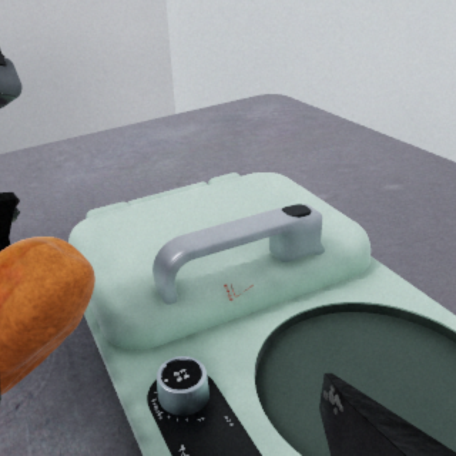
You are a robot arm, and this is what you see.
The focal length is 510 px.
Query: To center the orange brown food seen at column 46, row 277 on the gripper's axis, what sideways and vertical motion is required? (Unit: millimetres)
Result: 51 mm to the left and 12 mm down
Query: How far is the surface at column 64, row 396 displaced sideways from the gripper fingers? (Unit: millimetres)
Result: 83 mm to the left
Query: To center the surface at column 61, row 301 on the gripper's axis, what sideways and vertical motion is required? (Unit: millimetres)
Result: 44 mm to the left and 23 mm down
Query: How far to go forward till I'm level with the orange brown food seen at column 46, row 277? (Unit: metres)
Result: around 0.098 m
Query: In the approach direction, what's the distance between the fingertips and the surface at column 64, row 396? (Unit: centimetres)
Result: around 25.1 cm
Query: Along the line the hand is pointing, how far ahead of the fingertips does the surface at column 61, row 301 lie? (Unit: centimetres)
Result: around 9.7 cm
